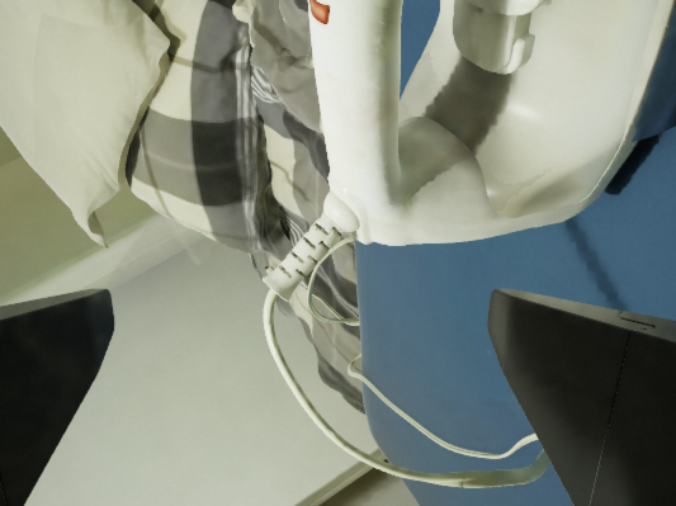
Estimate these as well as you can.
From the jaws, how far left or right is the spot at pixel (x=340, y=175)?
Something like 1.5 cm right.
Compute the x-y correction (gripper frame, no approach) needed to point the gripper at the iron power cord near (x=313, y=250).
Move the gripper 0.4 cm right and 3.6 cm down.
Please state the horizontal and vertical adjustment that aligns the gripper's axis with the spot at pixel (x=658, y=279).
The sideways and vertical offset from the gripper's axis to the spot at pixel (x=658, y=279) is 17.0 cm right and 6.6 cm down.
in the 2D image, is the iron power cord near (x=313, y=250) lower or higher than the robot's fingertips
The iron power cord near (x=313, y=250) is higher in the 2D image.
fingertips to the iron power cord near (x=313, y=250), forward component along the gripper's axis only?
The iron power cord near (x=313, y=250): 11.5 cm.
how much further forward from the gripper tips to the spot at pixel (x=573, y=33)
Still 10.7 cm.
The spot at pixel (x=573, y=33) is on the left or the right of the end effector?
From what I can see, right.
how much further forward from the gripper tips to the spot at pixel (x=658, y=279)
About 14.9 cm along the axis.
